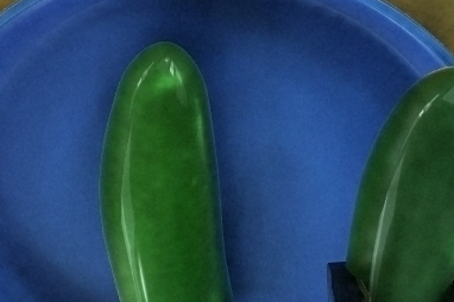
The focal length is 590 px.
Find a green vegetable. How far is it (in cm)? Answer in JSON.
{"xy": [162, 115], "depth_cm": 14.9}
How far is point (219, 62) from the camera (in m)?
0.173
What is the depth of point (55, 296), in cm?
22.8
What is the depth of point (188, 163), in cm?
15.9
